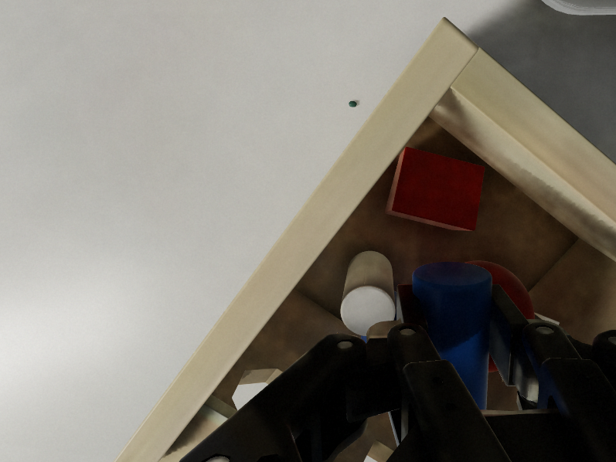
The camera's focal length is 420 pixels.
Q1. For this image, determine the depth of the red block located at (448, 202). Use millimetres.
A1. Looks like 185 mm.

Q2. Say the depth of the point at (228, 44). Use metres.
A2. Roughly 0.222 m.

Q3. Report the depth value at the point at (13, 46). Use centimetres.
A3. Its depth is about 24.2 cm.

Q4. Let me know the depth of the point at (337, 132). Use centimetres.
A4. 22.5 cm, roughly.

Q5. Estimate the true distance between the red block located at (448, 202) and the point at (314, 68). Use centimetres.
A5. Roughly 9.8 cm.

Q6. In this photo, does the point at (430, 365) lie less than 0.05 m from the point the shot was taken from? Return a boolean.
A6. False

